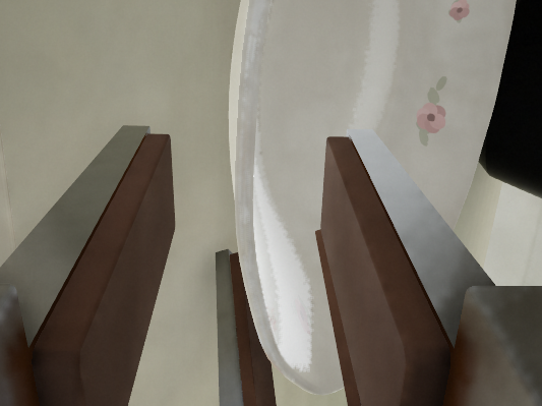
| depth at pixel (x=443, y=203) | 234 mm |
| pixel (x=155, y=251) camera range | 67 mm |
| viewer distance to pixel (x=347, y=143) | 76 mm |
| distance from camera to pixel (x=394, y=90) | 217 mm |
